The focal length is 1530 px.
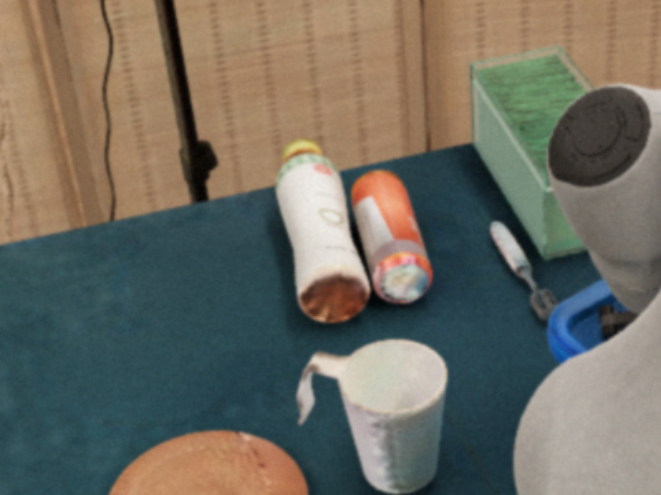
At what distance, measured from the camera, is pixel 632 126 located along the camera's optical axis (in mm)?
918

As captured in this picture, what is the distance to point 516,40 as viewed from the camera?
2084 millimetres

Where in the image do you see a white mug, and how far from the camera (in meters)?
[388,383], 1.192 meters

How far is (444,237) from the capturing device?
1.435 m

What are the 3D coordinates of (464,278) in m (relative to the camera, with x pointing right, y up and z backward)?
(0.121, -0.028, -1.384)

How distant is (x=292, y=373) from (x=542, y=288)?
24.0 centimetres

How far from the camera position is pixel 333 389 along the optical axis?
128.2cm

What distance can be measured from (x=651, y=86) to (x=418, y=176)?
2.497 feet

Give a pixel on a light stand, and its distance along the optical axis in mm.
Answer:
(201, 156), 1734 mm

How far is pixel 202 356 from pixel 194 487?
15.9 centimetres

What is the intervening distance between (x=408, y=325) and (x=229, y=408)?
0.581ft

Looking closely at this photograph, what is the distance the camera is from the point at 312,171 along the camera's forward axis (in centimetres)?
142.7

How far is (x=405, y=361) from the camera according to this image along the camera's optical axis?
3.874 feet

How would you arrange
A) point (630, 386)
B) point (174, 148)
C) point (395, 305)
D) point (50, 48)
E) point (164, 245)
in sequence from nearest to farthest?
point (630, 386)
point (395, 305)
point (164, 245)
point (50, 48)
point (174, 148)

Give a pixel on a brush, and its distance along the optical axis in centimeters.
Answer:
(542,297), 132.8 centimeters

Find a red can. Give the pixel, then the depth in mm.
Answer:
[388,222], 1372 mm

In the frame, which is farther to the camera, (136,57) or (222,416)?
(136,57)

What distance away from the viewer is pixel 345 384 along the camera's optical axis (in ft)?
3.794

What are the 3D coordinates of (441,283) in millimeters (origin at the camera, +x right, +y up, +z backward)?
(100, -33, -1381)

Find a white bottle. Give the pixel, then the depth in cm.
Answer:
[318, 290], 132.0 cm

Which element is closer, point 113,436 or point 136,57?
point 113,436

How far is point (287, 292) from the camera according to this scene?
4.562 ft
